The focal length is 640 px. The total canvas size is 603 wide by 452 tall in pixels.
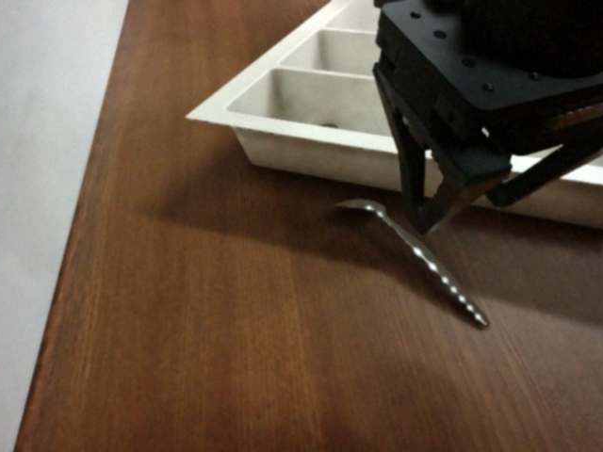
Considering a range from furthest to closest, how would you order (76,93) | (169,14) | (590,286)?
(169,14) → (76,93) → (590,286)

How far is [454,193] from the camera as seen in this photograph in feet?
0.78

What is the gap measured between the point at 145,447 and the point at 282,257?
142 mm

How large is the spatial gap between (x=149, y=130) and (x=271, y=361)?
0.965 ft

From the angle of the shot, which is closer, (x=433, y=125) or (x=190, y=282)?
(x=433, y=125)

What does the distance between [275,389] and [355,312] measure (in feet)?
0.21

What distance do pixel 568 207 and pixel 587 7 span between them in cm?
20.3

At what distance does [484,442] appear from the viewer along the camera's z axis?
278 mm

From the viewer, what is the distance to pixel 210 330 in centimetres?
35.2

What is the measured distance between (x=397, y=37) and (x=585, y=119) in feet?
0.24

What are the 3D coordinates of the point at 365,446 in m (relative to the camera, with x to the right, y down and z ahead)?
(0.028, 0.098, 0.283)

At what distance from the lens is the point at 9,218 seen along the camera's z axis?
0.35m

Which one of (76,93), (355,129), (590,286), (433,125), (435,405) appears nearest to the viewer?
(433,125)

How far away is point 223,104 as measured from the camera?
1.514ft

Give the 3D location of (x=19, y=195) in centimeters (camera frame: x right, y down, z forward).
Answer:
(-16.1, -1.7, 36.5)

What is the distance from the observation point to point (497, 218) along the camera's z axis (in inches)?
15.77

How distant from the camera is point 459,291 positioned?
34.4cm

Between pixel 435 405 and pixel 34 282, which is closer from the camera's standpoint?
pixel 435 405

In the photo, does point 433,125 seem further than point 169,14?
No

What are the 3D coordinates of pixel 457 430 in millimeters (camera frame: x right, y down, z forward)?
(69, 91, 284)

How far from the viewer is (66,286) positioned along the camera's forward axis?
39.6cm

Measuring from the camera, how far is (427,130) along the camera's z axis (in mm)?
235

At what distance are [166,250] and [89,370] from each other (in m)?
0.10
